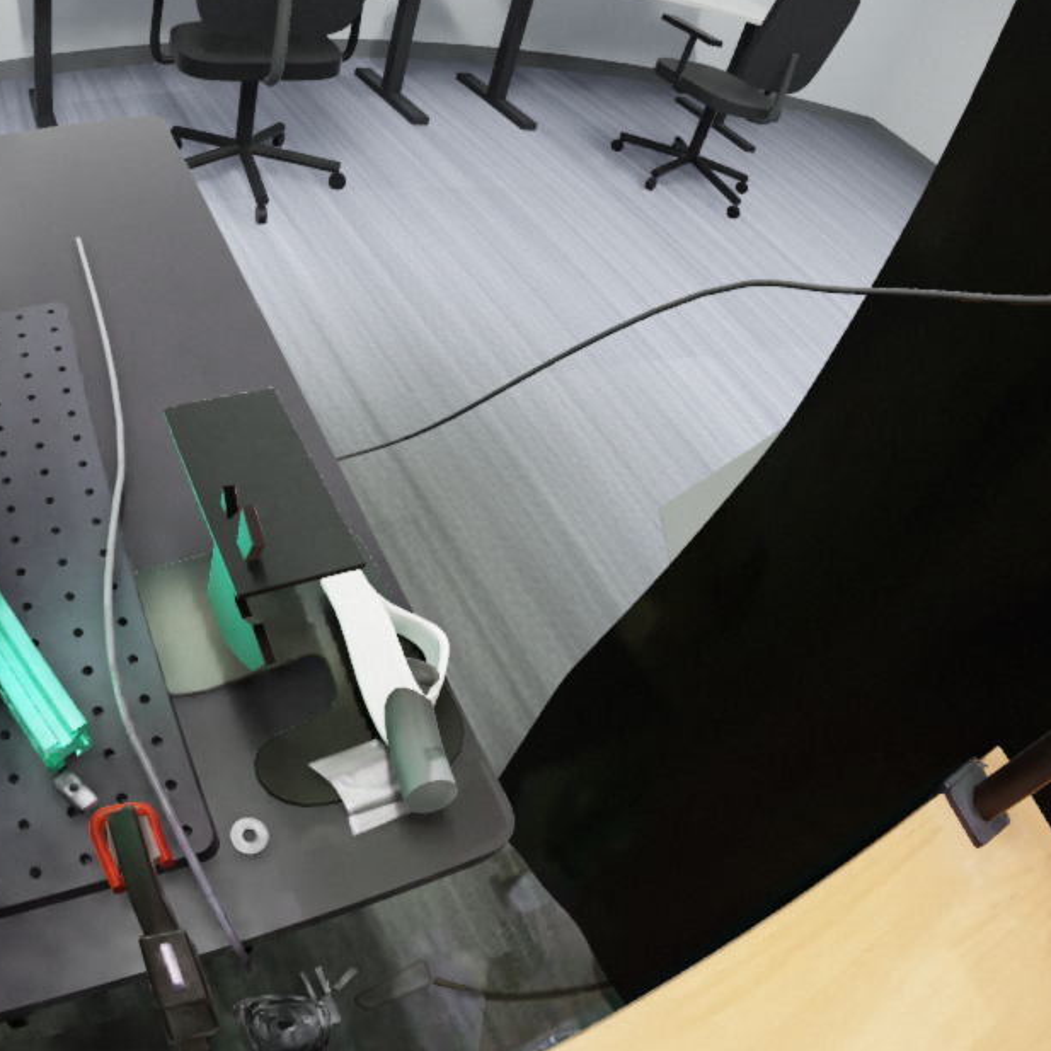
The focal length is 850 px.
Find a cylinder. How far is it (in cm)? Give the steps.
Pixel: (399, 699)
Edge pixels: (364, 700), (446, 670)
Apparent size = √((446 - 364)² + (700 - 670)²) = 87 px
Physical size ≈ 4.6 cm
Distance = focal length × physical size / apparent size = 850 × 4.6 / 87 = 44.9 cm
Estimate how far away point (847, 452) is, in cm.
59.4
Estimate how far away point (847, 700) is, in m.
0.693
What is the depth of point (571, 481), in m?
1.870
